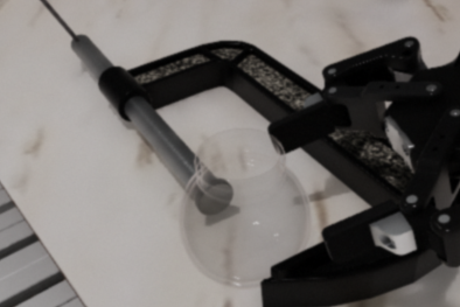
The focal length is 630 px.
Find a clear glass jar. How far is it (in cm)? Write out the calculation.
Pixel: (238, 203)
Edge pixels: (203, 141), (270, 268)
Apparent size = √((270 - 203)² + (268 - 141)²) = 144 px
True size ≈ 7.8 cm
Depth = focal length × true size / apparent size = 630 × 7.8 / 144 = 34.1 cm
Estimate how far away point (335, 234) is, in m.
0.302
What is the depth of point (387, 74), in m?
0.397
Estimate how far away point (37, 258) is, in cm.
42.0
